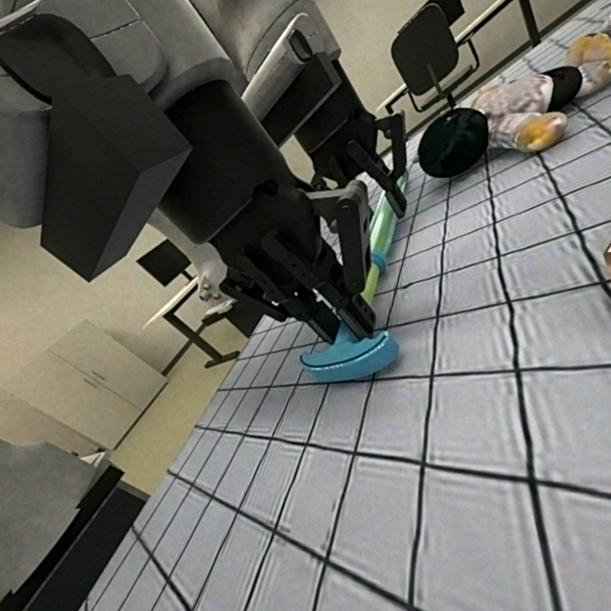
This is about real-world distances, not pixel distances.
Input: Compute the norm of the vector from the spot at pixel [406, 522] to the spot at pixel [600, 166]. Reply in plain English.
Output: Measured in 3D, the distance from the spot at pixel [406, 522] to the spot at pixel [600, 166] is 25.6 cm.
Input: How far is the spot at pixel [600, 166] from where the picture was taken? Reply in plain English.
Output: The spot at pixel [600, 166] lies at roughly 18.9 cm from the camera.
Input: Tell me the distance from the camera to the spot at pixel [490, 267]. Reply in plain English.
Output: Along the camera's viewing axis, the spot at pixel [490, 267] is 18.5 cm out.
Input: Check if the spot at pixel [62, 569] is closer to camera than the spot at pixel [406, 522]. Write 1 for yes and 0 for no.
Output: 0
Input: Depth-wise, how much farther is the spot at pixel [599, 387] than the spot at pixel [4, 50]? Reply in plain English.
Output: From the camera, the spot at pixel [599, 387] is more distant than the spot at pixel [4, 50] by 3.4 cm.
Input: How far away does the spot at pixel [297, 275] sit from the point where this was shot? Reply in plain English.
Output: The spot at pixel [297, 275] sits 16.4 cm from the camera.
